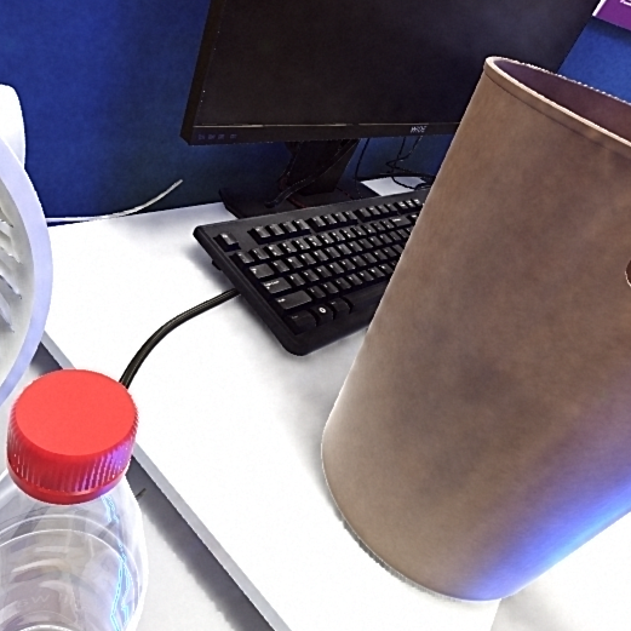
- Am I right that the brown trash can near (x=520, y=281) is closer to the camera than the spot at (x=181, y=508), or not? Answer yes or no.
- Yes
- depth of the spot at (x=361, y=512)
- ~326 mm
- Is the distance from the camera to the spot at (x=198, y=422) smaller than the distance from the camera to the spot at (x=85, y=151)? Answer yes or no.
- Yes
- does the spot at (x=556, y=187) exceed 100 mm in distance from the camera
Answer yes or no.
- Yes
